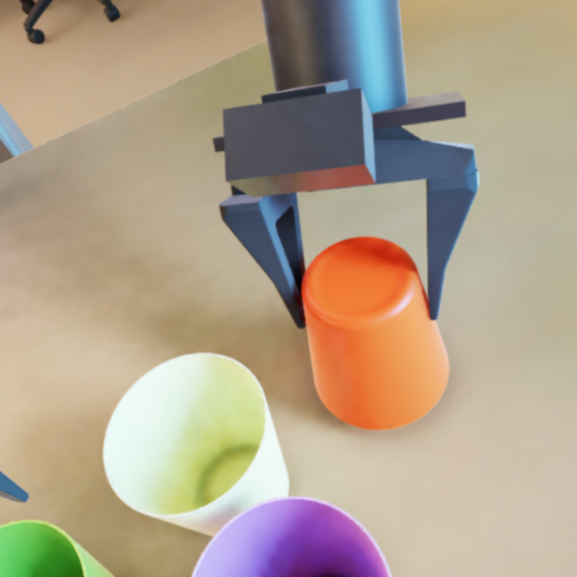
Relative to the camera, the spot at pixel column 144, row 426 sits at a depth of twenty-nine centimetres.
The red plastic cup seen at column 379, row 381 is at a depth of twenty-eight centimetres.
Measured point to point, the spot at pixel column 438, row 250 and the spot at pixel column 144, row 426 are seventeen centimetres apart.
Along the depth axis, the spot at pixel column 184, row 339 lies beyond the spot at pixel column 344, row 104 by twenty-four centimetres.
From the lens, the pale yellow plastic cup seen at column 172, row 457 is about thirty-one centimetres away.
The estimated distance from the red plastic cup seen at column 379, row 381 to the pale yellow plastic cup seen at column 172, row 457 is twelve centimetres.
